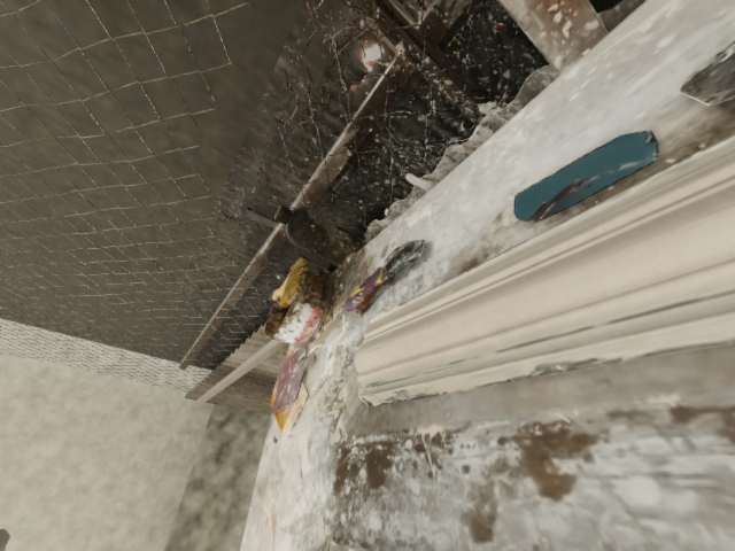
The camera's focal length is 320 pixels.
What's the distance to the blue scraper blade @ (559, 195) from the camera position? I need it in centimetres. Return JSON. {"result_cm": 27.2}
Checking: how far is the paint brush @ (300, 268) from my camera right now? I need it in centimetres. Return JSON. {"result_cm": 57.0}
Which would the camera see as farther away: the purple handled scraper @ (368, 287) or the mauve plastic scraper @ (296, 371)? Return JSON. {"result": "mauve plastic scraper"}
